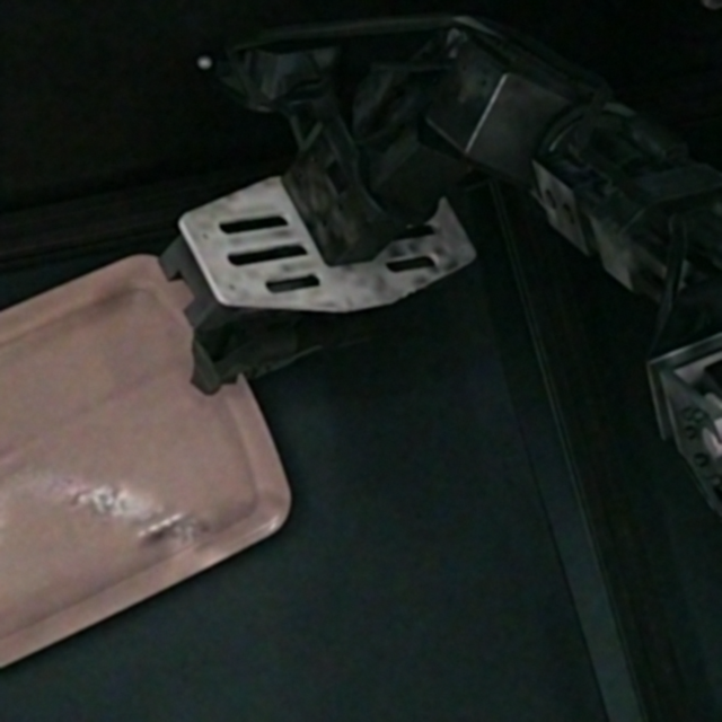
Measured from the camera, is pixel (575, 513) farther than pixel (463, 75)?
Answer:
yes
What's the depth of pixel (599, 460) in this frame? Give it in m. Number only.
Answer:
1.075
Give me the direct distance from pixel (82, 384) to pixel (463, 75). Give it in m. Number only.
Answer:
0.303
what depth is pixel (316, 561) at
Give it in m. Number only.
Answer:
1.069
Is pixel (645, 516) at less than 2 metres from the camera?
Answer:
yes
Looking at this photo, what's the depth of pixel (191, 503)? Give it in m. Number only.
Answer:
1.072
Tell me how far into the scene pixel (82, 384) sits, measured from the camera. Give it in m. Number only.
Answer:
1.088
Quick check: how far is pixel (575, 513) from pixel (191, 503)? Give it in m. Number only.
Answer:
0.173
